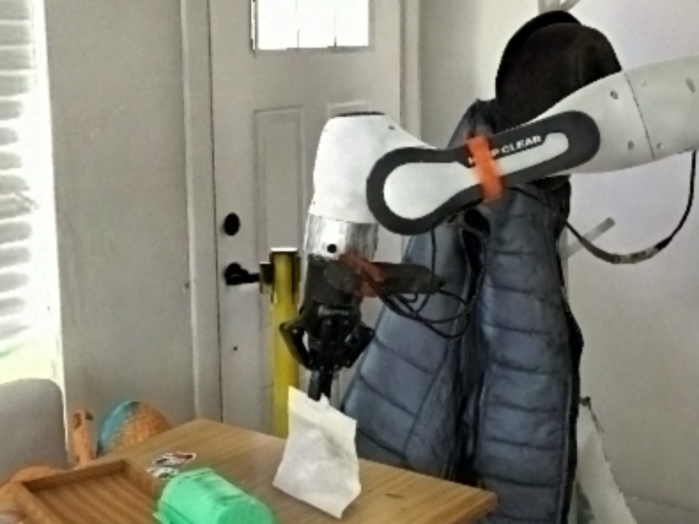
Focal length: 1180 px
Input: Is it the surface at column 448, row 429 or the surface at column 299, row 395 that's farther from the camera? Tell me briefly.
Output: The more distant is the surface at column 448, row 429.
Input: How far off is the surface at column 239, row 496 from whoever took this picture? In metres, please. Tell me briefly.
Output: 1.25m.
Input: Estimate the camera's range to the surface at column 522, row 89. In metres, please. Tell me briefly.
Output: Its depth is about 1.83m.
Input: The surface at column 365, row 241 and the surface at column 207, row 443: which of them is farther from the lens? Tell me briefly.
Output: Probably the surface at column 207, row 443.
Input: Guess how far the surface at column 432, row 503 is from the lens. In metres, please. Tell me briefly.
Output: Estimated at 1.50m.
